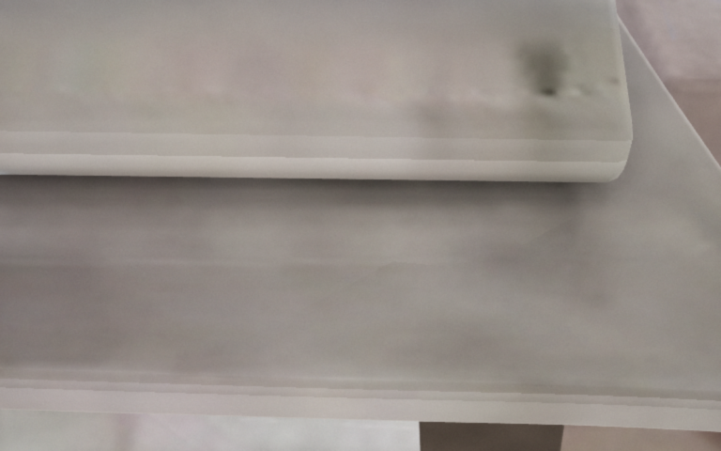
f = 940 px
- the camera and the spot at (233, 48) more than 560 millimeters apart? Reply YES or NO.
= NO.
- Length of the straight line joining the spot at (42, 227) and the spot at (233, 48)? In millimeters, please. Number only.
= 65
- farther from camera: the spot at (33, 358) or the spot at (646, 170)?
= spot at (646, 170)
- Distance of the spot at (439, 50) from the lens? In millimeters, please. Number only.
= 235
